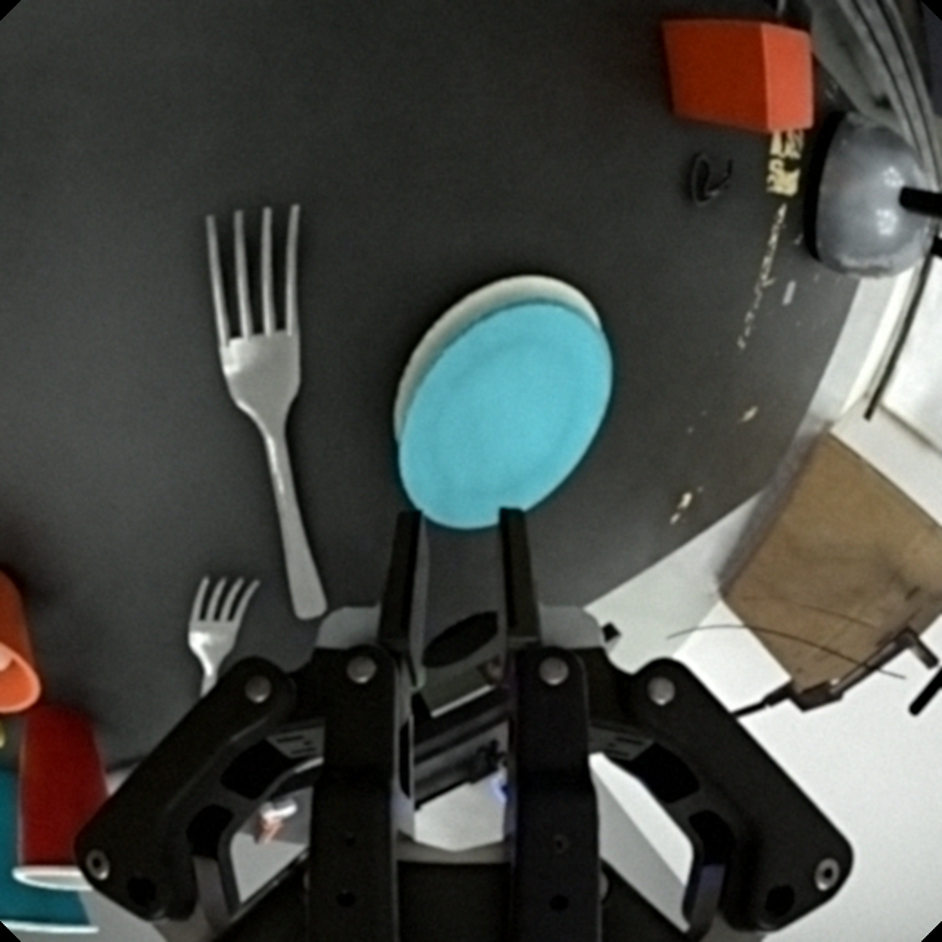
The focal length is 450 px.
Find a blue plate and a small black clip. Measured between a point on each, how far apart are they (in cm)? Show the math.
Blue plate: at (493, 395), depth ≈ 16.7 cm
Small black clip: at (692, 174), depth ≈ 15.7 cm
Offset across the image ≈ 14.2 cm
Depth offset = 16.7 - 15.7 = 1.0 cm
Straight-line distance = sqrt(offset across the image^2 + depth offset^2) = sqrt(14.2^2 + 1.0^2) = 14.2 cm
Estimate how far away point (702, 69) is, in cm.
10.6
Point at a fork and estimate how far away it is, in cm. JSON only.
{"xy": [274, 379], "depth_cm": 12.8}
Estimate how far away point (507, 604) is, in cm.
8.3
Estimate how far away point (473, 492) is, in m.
0.192
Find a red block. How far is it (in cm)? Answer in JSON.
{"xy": [744, 77], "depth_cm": 9.5}
